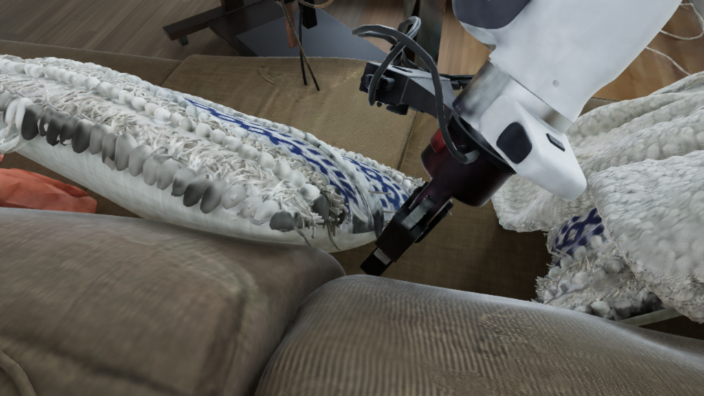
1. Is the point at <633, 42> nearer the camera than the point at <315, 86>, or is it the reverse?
the point at <633, 42>
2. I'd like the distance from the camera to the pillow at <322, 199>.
about 34.2 cm
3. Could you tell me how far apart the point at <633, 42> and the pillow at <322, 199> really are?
about 24.6 cm
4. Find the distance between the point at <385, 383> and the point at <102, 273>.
about 15.7 cm
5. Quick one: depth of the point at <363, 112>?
about 90.2 cm
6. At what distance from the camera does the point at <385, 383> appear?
about 21.9 cm
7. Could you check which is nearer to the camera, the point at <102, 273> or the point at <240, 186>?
the point at <102, 273>
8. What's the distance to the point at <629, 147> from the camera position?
about 49.0 cm
